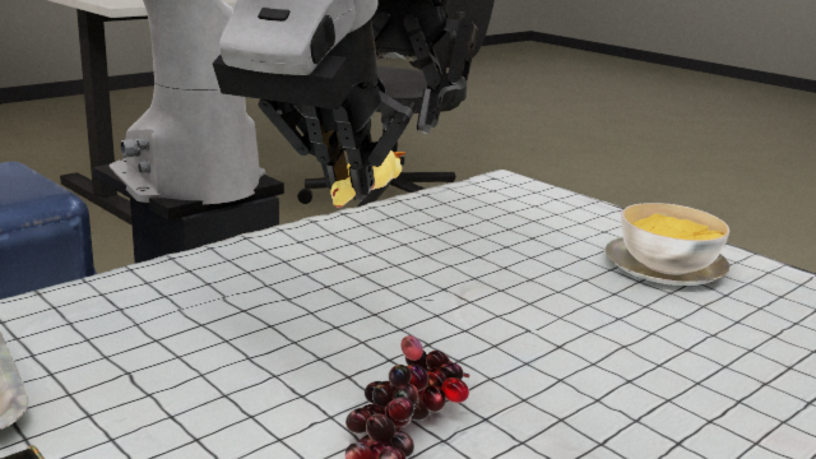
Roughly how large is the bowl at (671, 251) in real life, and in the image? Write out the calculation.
Actual size ≈ 10.6 cm
Edge pixels: (622, 233), (724, 245)
Apparent size = √((724 − 622)² + (245 − 233)²) = 103 px
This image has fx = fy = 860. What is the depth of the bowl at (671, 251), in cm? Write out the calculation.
Depth = focal length × actual size / apparent size = 860 × 10.6 / 103 = 88.5 cm
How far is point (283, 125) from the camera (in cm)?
69.9
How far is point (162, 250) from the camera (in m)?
1.10
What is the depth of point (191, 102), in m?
1.03
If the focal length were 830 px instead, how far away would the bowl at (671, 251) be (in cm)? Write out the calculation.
Depth = focal length × actual size / apparent size = 830 × 10.6 / 103 = 85.4 cm
